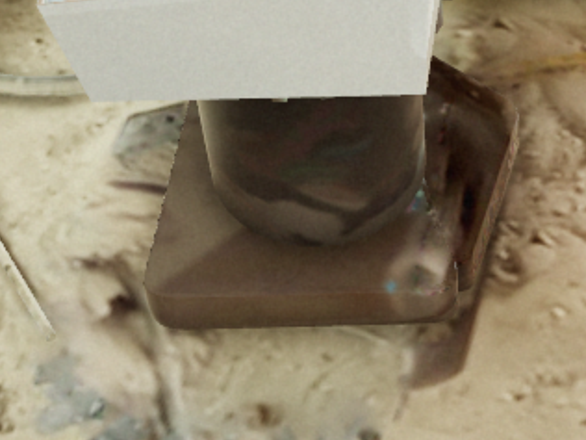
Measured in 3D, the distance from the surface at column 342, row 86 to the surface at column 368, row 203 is 13.6 cm.
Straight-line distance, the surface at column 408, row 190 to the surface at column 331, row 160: 5.8 cm.
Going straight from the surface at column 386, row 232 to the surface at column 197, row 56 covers 18.6 cm.
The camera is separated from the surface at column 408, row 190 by 88.1 cm.
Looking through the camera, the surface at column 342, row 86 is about 73.3 cm away.
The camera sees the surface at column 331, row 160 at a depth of 83.3 cm.
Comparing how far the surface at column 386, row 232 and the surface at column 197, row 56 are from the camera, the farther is the surface at column 386, row 232.
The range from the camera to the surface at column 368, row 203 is 86.4 cm.
